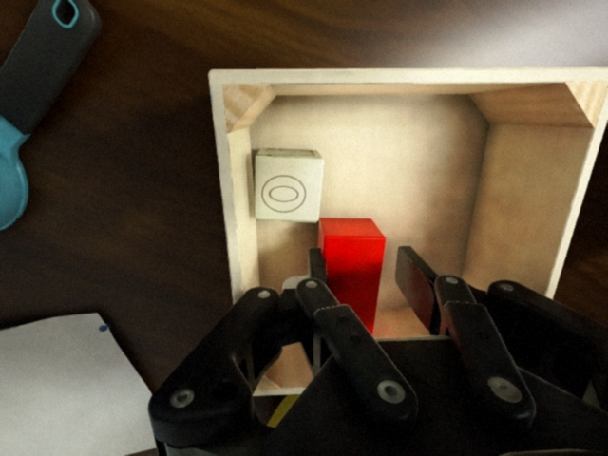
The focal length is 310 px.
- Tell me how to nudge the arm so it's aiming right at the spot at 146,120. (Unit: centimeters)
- The offset is 10.7 cm to the left and 7.3 cm up.
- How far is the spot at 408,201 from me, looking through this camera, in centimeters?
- The camera is 17.3 cm from the spot at 408,201.
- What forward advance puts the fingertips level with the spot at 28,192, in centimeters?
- Approximately 1.2 cm.
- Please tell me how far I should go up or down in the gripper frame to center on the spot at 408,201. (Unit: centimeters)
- In the tool frame, the vertical correction needed to align with the spot at 408,201 is 3.0 cm up.
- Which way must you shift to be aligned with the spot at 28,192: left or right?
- It's left for the spot at 28,192.
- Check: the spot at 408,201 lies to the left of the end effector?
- No
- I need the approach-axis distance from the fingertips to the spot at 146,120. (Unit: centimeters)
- Roughly 1.4 cm.
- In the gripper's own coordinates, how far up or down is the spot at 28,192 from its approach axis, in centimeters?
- Jog 3.7 cm up.
